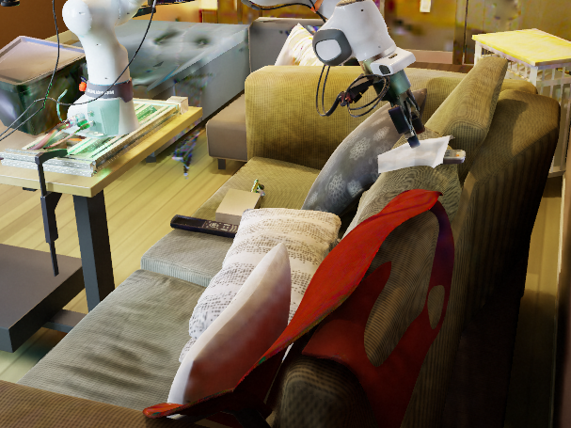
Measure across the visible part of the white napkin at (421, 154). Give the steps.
Real size ~ 14.9 cm
Endpoints: (378, 162), (445, 150)
Size in the image = sqrt((445 - 378)**2 + (162 - 150)**2) = 68 px
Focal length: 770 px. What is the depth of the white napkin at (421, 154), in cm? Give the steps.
Depth = focal length * real size / size in the image = 770 * 14.9 / 68 = 168.7 cm
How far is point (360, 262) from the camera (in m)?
1.160
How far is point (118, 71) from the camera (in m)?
2.053
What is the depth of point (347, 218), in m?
2.351
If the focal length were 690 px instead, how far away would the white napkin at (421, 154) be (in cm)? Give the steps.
Depth = focal length * real size / size in the image = 690 * 14.9 / 68 = 151.2 cm
